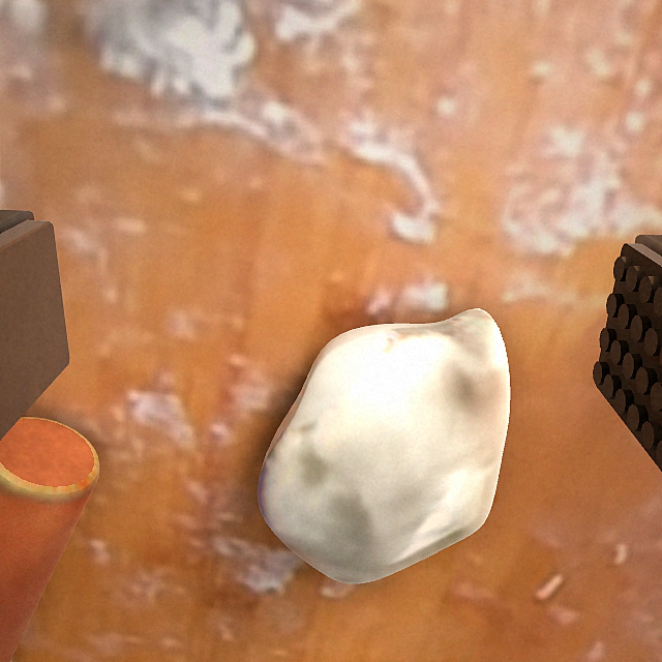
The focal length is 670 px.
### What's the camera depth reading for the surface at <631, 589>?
Close to 206 mm.

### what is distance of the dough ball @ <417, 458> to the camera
The camera is 154 mm from the dough ball @ <417, 458>.

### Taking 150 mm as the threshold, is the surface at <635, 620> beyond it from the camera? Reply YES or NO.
YES.

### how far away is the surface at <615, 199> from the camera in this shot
Around 161 mm.

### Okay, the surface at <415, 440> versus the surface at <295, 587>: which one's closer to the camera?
The surface at <415, 440> sits closer.

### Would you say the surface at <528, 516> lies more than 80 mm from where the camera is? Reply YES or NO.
YES.

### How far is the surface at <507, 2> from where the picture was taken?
The surface at <507, 2> sits about 145 mm away.

